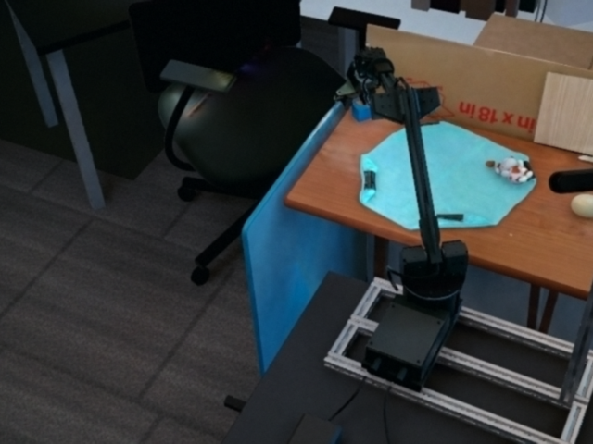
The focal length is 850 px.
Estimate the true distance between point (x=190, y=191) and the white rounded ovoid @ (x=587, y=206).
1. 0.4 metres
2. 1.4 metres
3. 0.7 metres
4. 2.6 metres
2
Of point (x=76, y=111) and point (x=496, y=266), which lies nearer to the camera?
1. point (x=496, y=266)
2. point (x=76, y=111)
1
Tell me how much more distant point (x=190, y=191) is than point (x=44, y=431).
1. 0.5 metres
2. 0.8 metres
1
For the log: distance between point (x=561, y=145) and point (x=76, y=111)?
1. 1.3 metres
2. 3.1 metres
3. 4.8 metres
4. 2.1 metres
1
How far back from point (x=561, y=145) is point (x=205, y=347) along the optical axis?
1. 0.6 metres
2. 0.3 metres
1
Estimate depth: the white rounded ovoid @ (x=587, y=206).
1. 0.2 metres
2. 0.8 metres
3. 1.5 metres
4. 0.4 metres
3
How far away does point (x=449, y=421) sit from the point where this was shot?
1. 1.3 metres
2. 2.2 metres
1
